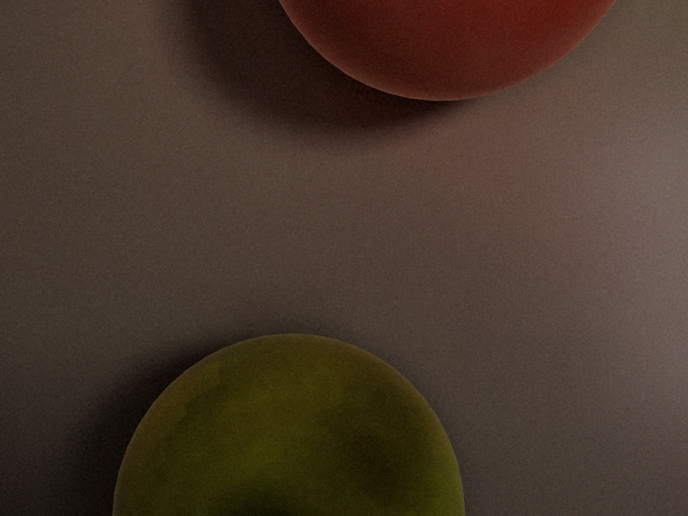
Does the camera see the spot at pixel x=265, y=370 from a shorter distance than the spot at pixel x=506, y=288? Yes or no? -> Yes
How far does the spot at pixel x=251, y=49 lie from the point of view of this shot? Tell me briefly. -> Approximately 0.184m.
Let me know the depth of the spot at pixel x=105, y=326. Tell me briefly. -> Estimated at 0.180m.
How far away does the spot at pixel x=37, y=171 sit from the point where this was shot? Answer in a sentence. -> I'd estimate 0.183m.
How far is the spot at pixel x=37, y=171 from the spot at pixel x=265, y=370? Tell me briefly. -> approx 0.092m
